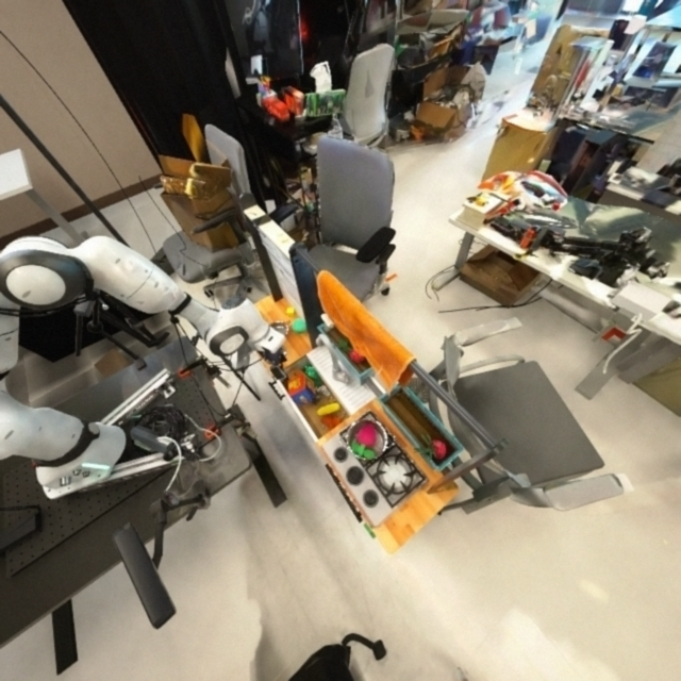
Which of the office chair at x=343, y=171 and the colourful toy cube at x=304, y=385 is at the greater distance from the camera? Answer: The office chair is further away.
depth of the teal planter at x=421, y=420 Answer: Roughly 0.879 m from the viewpoint.
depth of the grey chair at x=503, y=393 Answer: Close to 1.163 m.
